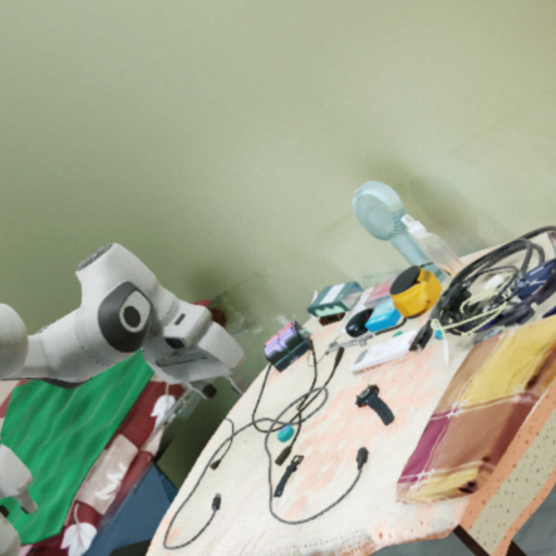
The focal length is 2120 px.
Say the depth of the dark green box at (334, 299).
The depth is 3.76 meters.

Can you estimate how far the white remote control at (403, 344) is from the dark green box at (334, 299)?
Roughly 0.33 meters.

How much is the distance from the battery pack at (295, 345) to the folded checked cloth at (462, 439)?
Looks like 0.79 meters.

